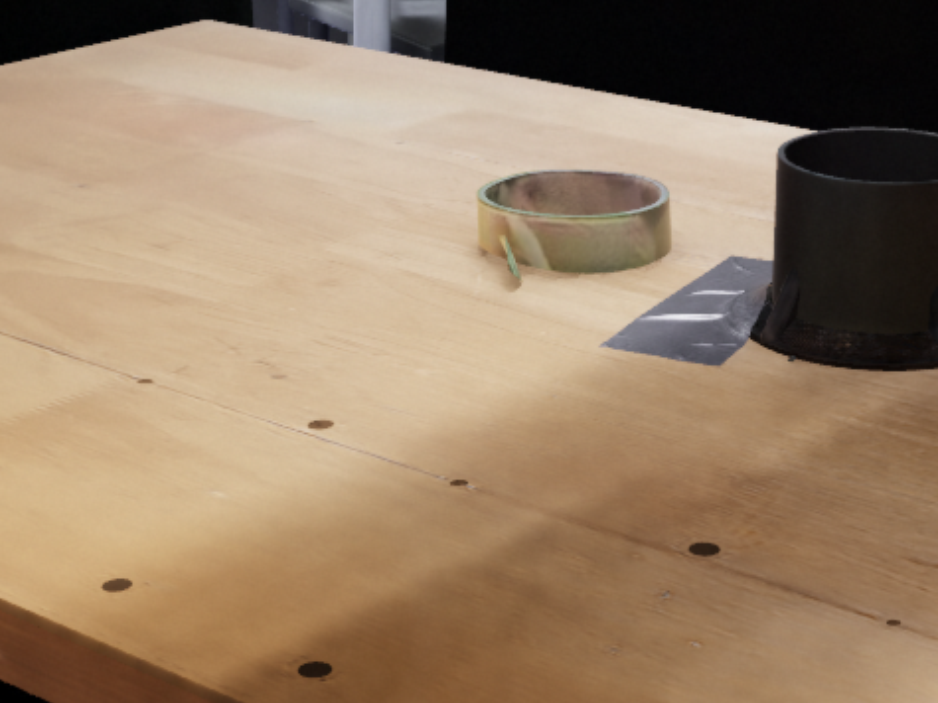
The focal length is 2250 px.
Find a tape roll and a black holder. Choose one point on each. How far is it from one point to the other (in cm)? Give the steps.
Tape roll: pixel (617, 234), depth ≈ 92.0 cm
Black holder: pixel (858, 303), depth ≈ 82.7 cm
Offset in the image plane ≈ 9.1 cm
Depth offset = 92.0 - 82.7 = 9.3 cm
Distance = sqrt(offset in the image plane^2 + depth offset^2) = sqrt(9.1^2 + 9.3^2) = 13.0 cm
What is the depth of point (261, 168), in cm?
107.5
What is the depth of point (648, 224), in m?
0.93
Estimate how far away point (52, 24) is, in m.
1.38
